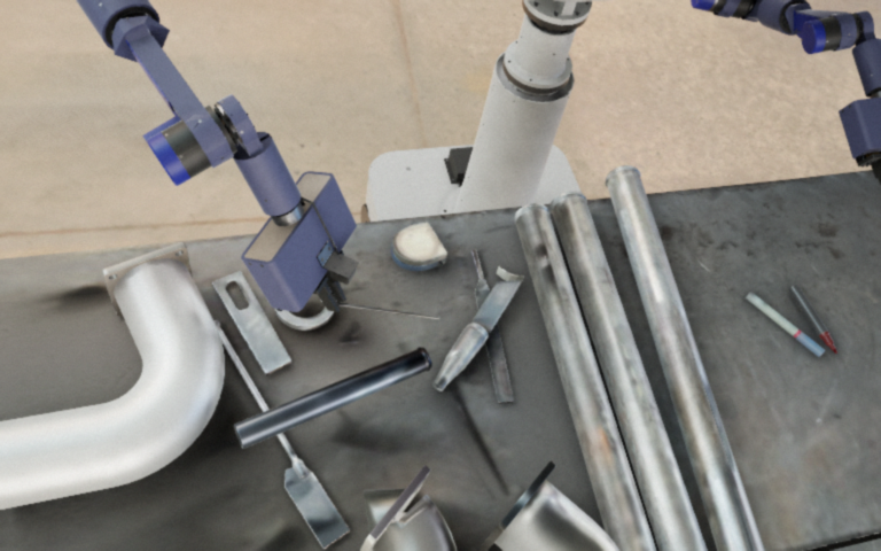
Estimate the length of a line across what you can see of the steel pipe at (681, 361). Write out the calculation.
True size ≈ 5.3 cm
Endpoints: (662, 368), (699, 356)
Apparent size = sqrt((699 - 662)^2 + (368 - 356)^2) = 39 px
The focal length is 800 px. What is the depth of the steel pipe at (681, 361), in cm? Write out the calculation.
Depth = focal length * true size / apparent size = 800 * 5.3 / 39 = 108.7 cm
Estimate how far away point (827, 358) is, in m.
1.20
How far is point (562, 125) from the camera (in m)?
2.68
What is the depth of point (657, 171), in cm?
262.1
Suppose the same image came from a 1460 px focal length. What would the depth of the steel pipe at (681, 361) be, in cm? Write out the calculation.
Depth = focal length * true size / apparent size = 1460 * 5.3 / 39 = 198.4 cm
